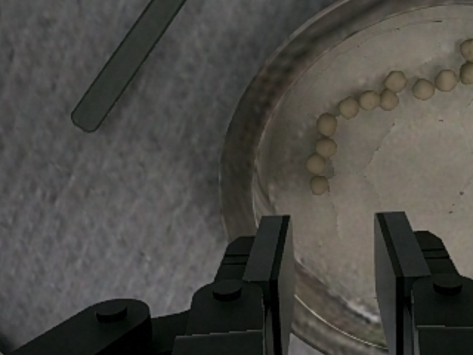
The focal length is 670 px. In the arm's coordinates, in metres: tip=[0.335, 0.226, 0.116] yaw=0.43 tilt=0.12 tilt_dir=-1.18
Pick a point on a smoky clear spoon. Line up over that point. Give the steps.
Smoky clear spoon: pixel (86, 110)
Going straight down, the gripper lands at: (330, 158)
Offset right in the image: about -0.082 m
Offset up in the image: about 0.012 m
Image right, in the arm's axes = (cos(yaw), sin(yaw)) = (cos(0.43), sin(0.43)) = (0.909, 0.417)
Image up, in the arm's axes = (-sin(yaw), cos(yaw)) = (-0.417, 0.909)
Move = offset right * image right + offset up * image up = -0.082 * (0.909, 0.417) + 0.012 * (-0.417, 0.909) = (-0.080, -0.023) m
New position = tip + move = (0.335, 0.226) + (-0.080, -0.023) = (0.255, 0.203) m
Distance to move = sqrt((-0.080)^2 + (-0.023)^2) = 0.083 m
Lined up before the move (within 0.02 m)? 0.083 >= 0.02, so no
